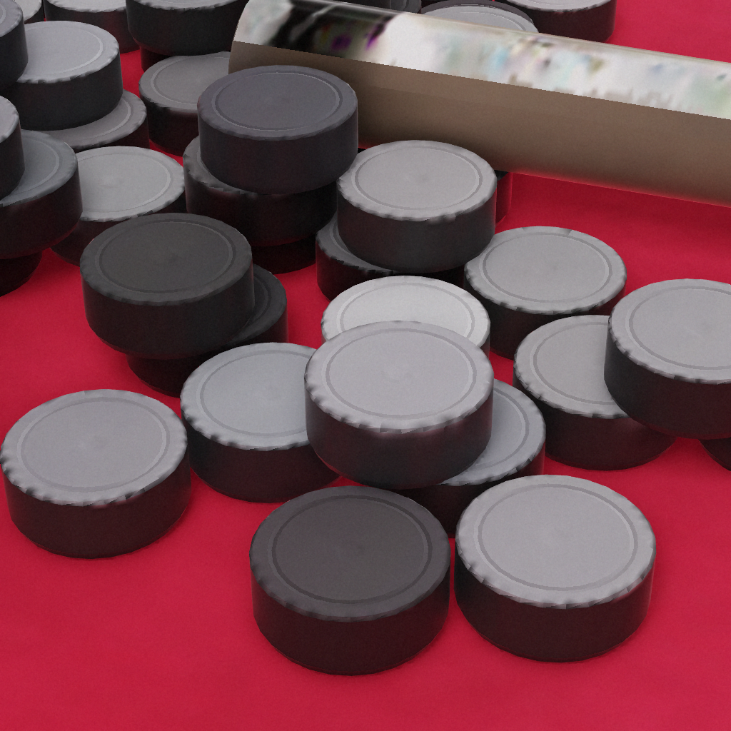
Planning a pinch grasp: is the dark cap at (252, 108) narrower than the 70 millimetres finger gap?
Yes.
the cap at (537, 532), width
34 millimetres.
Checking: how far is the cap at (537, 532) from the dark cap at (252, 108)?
122 millimetres.
